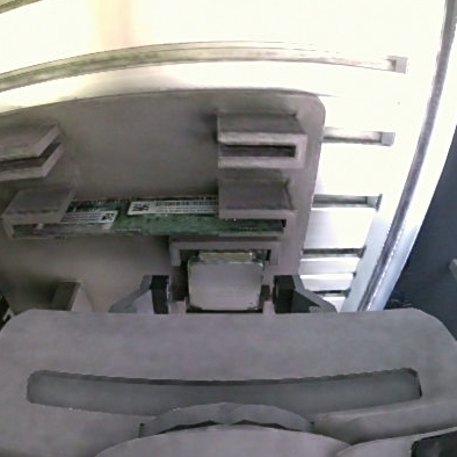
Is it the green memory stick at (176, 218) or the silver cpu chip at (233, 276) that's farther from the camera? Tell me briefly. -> That's the silver cpu chip.
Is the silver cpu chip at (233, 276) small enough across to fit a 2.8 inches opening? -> Yes.
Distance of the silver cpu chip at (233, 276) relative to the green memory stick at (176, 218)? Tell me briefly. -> Best guess: 2.0 inches.
